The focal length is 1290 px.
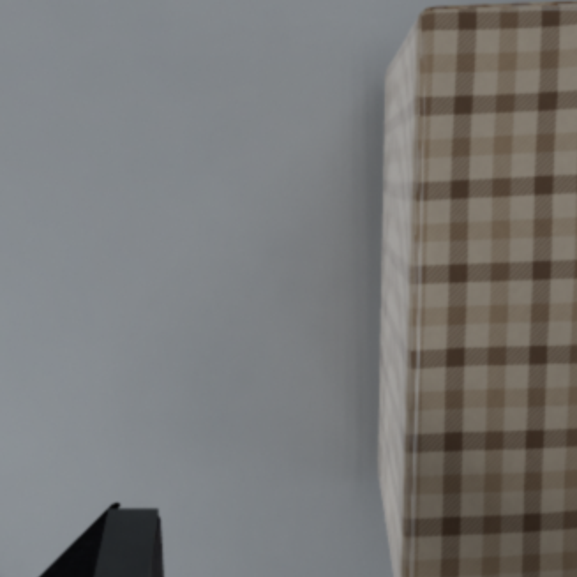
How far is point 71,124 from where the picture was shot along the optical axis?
0.316 meters

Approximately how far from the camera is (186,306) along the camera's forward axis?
0.317 metres

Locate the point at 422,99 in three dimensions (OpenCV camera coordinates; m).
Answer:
(0.022, -0.031, 0.211)

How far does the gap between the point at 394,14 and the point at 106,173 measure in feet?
0.262

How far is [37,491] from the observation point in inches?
12.62

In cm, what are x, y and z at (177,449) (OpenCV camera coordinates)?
(-2.8, 4.0, 31.9)

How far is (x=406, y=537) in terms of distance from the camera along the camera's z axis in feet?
0.702

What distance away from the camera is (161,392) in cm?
31.9

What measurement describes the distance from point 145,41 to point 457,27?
4.86 inches

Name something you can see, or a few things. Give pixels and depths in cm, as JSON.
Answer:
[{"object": "bigger plaid box", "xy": [456, 397], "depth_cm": 21.2}]

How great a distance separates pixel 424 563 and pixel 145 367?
4.83 inches

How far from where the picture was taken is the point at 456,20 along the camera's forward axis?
0.209m

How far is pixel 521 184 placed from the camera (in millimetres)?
210

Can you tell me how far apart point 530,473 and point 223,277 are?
0.123m

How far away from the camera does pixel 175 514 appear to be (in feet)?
1.050
